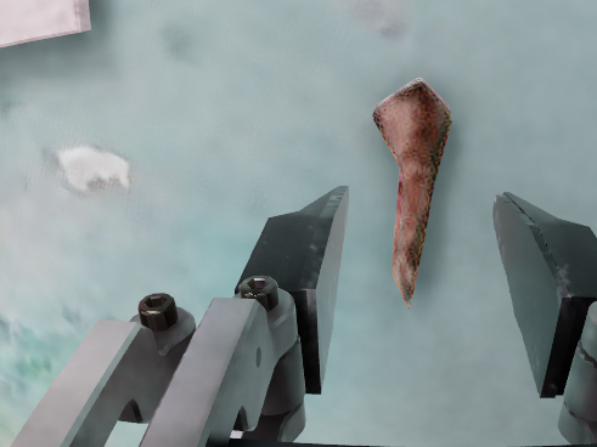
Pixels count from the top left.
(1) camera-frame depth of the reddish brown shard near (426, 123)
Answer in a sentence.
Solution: That's 15.0 centimeters.
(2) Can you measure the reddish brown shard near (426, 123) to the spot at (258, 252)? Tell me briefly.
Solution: approx 7.6 centimeters
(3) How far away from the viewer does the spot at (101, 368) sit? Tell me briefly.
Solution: 5.4 centimeters, roughly.
